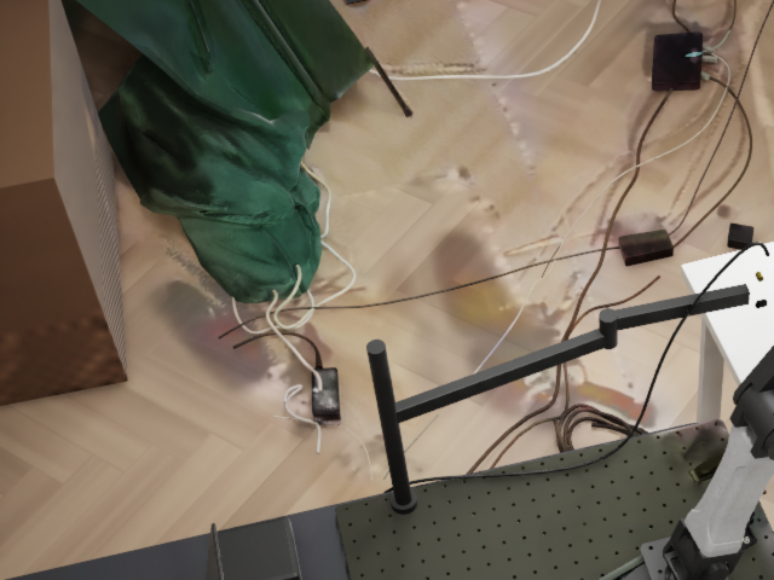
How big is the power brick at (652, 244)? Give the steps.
Actual span ≈ 11.9 cm
Endpoints: (620, 252), (671, 240)
Span in the image = sqrt((671 - 620)^2 + (252 - 240)^2) = 52 px
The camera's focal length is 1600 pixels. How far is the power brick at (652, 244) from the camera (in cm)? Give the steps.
Depth = focal length * actual span / span in the image = 1600 * 11.9 / 52 = 366.2 cm
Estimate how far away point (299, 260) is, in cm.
367.8
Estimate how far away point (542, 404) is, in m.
3.416
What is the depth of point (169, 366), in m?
3.597
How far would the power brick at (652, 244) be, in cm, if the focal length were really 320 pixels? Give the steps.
Depth = focal length * actual span / span in the image = 320 * 11.9 / 52 = 73.2 cm
